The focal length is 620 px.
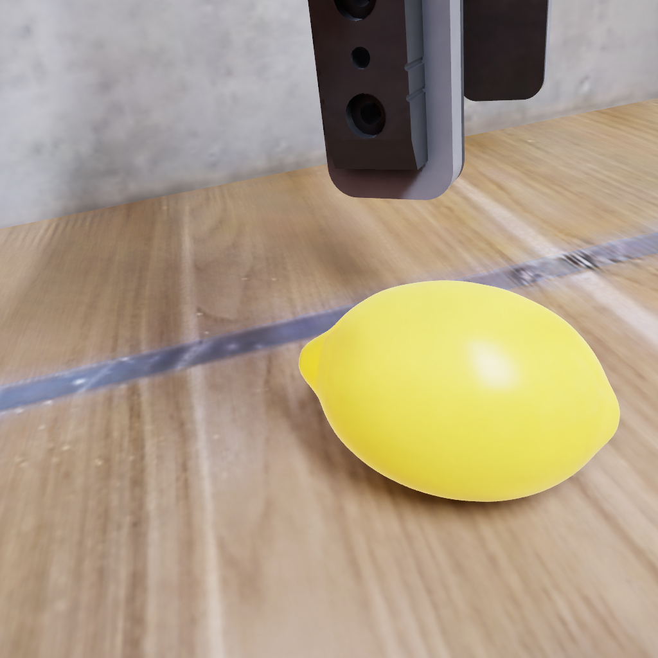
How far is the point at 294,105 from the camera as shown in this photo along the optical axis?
17.15 inches

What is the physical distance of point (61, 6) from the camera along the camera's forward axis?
0.378m

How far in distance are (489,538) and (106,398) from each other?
153 millimetres

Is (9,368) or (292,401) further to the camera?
(9,368)

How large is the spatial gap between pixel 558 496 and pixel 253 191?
31.7 centimetres

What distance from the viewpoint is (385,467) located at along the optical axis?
15.7 centimetres

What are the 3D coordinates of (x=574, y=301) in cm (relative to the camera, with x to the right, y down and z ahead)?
(10.2, -1.2, 25.5)

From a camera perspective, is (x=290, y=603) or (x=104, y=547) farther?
(x=104, y=547)

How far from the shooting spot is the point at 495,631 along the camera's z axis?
0.141m

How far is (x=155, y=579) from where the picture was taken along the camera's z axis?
0.541ft

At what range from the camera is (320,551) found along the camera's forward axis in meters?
0.166

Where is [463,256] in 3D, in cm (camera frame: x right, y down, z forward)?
(6.6, -3.5, 30.2)

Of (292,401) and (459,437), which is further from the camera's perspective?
(292,401)

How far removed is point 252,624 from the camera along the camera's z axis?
150 millimetres

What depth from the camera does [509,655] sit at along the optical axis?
13.6cm

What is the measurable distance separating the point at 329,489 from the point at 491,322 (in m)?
0.073

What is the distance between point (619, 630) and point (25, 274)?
0.339m
